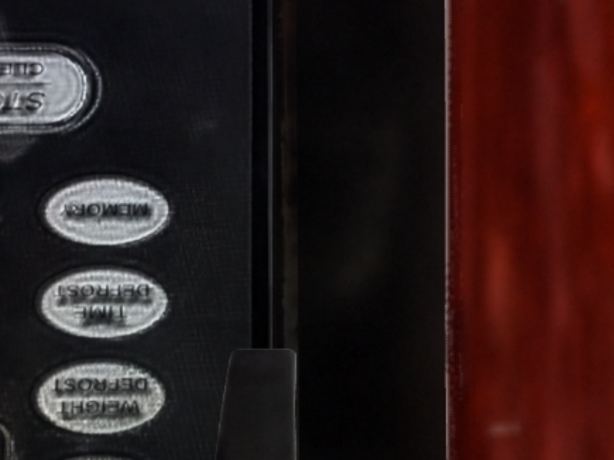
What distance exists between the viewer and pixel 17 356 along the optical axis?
19.9 cm

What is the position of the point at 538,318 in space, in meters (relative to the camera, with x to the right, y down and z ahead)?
(0.025, 0.009, 0.153)

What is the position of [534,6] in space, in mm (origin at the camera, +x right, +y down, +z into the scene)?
(26, -26, 164)

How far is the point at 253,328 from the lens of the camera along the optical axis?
20.4 cm

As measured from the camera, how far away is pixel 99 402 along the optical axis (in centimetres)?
19.7

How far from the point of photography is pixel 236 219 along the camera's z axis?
0.667 ft

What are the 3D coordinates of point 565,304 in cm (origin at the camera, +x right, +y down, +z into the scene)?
(2.8, 0.8, 15.3)

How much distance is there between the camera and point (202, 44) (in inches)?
8.24

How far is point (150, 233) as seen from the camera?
0.203 meters

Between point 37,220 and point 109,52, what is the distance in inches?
1.05

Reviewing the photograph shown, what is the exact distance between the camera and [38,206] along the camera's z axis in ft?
0.669

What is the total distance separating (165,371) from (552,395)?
0.217ft

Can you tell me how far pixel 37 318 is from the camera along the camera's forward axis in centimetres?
20.0

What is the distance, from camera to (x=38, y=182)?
205 millimetres
